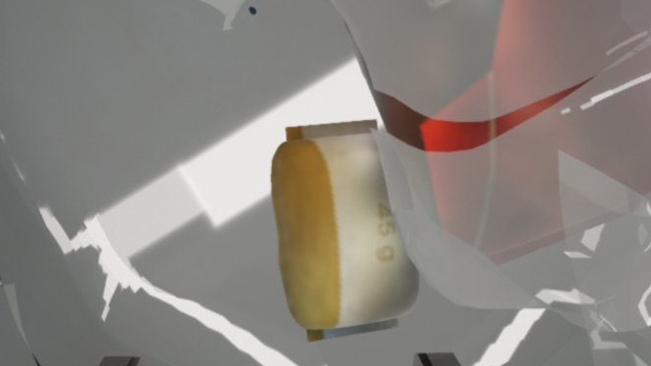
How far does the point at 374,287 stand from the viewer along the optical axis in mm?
214

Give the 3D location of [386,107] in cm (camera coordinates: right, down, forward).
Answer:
(1.6, -2.0, 21.3)

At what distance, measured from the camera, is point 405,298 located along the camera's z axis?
22.0 centimetres

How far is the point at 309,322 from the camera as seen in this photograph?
0.225 m

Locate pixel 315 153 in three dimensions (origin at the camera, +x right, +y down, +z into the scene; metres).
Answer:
(-0.003, -0.008, 0.219)

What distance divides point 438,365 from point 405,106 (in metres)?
0.081

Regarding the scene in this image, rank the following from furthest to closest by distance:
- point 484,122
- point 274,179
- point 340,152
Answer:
point 274,179, point 340,152, point 484,122

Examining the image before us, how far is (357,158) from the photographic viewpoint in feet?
0.708

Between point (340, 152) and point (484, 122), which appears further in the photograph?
point (340, 152)

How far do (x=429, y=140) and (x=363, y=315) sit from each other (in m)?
0.051

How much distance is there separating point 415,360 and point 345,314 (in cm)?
6.8

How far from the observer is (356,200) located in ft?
0.697

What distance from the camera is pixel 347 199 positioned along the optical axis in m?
0.212

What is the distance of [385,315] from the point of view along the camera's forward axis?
0.223 metres

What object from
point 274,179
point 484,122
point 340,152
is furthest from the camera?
point 274,179

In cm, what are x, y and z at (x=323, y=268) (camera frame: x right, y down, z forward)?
(-0.1, 2.3, 21.5)

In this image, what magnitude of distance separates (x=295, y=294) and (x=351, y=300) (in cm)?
2.0

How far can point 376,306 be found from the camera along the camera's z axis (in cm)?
21.8

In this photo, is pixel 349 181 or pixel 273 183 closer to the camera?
pixel 349 181

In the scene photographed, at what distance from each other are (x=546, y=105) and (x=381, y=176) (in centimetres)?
4.6

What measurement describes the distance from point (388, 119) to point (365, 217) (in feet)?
0.086

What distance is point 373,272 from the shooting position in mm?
213
